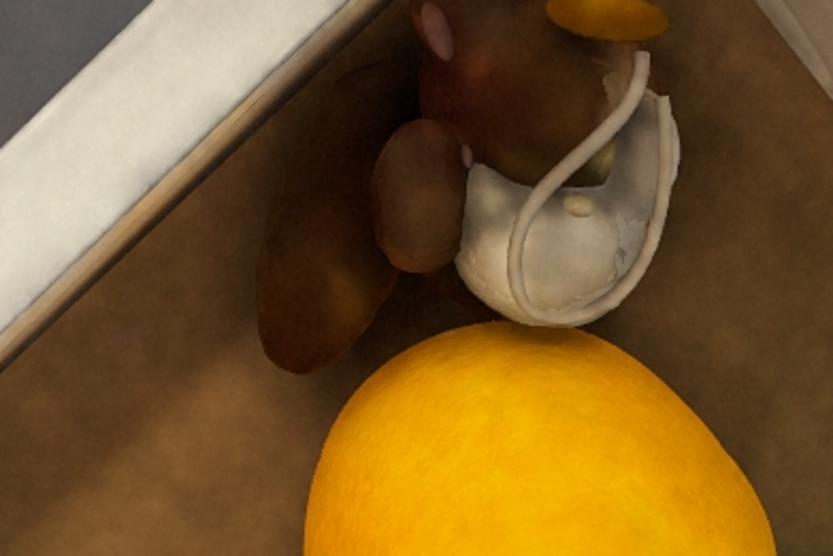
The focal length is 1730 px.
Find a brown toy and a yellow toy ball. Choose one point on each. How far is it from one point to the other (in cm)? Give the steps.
Brown toy: at (563, 64), depth ≈ 19.8 cm
Yellow toy ball: at (554, 467), depth ≈ 19.8 cm
Difference in the image plane ≈ 4.6 cm
Depth difference = 19.8 − 19.8 = 0.0 cm
Straight-line distance = √(difference in the image plane² + depth difference²) = √(4.6² + 0.0²) = 4.6 cm
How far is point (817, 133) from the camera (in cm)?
24.0
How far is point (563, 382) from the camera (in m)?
0.205
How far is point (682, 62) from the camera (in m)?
0.237
